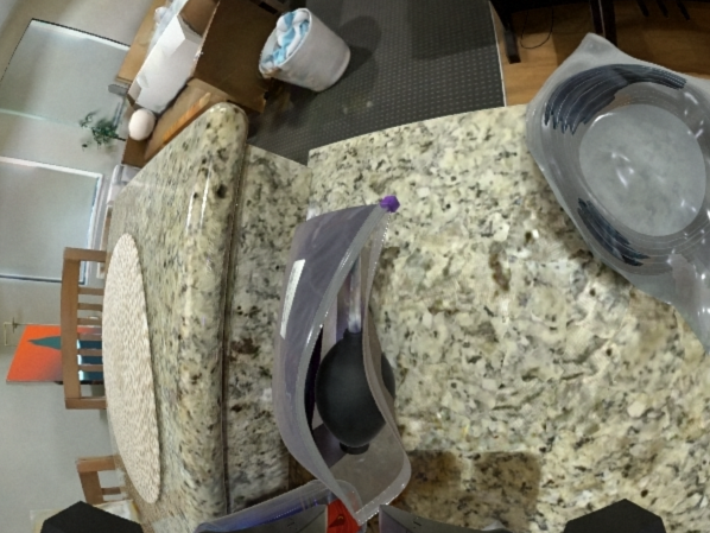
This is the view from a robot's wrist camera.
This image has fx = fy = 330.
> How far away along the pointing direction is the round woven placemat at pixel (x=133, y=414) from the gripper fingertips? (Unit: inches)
7.3
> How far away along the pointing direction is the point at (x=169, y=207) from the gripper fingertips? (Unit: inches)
3.8
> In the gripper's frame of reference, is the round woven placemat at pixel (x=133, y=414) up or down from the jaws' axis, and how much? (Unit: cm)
2.3 down
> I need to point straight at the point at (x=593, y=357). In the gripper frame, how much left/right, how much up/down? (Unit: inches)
5.3 to the right, 2.7 up
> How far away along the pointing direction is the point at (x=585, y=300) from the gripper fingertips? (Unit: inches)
0.3
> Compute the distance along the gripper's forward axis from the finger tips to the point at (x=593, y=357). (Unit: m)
0.006
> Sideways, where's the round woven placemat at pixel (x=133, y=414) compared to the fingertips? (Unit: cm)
26.0 to the left
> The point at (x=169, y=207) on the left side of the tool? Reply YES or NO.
YES
